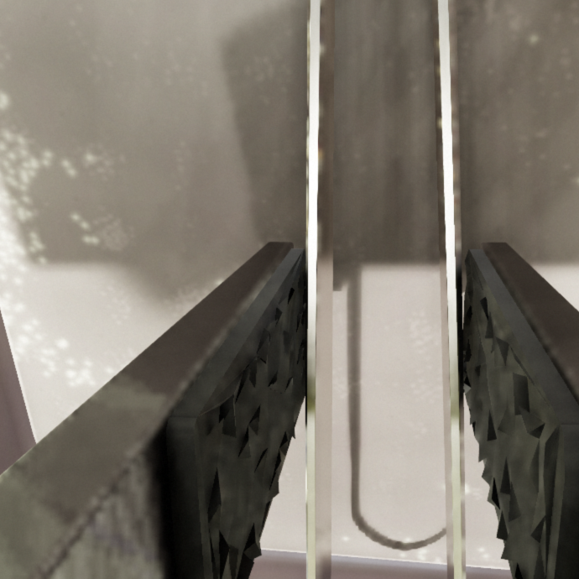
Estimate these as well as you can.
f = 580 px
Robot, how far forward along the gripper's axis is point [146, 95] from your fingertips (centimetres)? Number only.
2.2

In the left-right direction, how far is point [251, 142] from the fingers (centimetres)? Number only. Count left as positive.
2.6

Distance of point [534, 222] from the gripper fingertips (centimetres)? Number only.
4.1

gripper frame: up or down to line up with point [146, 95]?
up

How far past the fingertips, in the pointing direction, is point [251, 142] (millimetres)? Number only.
24

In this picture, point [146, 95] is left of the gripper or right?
left

